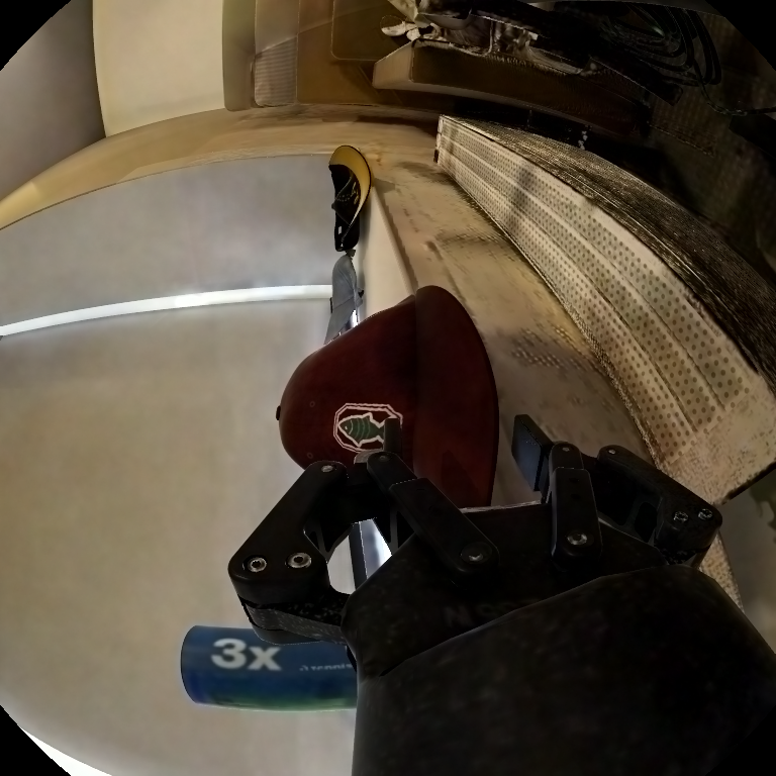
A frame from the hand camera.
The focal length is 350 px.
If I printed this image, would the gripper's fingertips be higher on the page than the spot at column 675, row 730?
Yes
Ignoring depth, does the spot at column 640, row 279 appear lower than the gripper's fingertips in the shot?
No
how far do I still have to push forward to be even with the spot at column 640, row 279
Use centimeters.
8.6 cm
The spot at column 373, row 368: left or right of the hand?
Left
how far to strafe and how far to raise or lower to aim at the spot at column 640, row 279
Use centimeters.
Right 17.2 cm, then up 8.9 cm
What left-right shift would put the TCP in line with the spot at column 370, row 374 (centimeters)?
Left 4.6 cm
